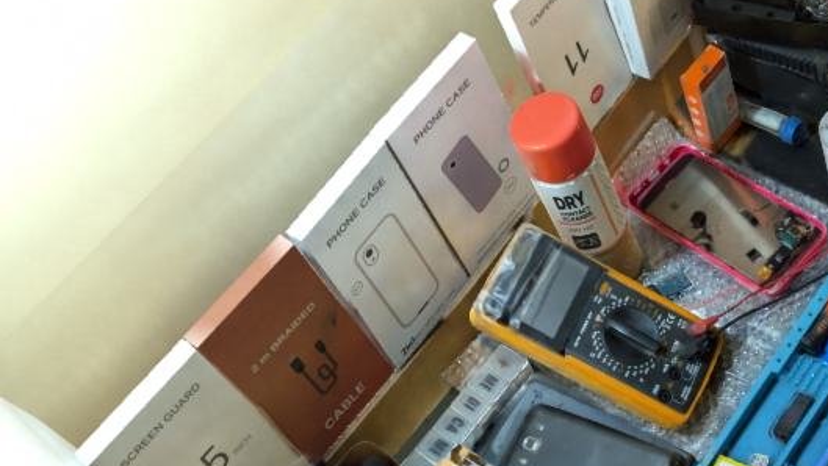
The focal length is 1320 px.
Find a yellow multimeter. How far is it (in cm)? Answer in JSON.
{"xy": [648, 358], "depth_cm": 99.6}
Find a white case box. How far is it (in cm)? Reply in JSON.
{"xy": [384, 257], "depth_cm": 96.5}
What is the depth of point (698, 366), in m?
1.003
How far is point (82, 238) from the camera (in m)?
0.834
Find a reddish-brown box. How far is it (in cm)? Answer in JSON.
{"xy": [265, 332], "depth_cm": 90.4}
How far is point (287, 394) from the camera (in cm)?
94.5
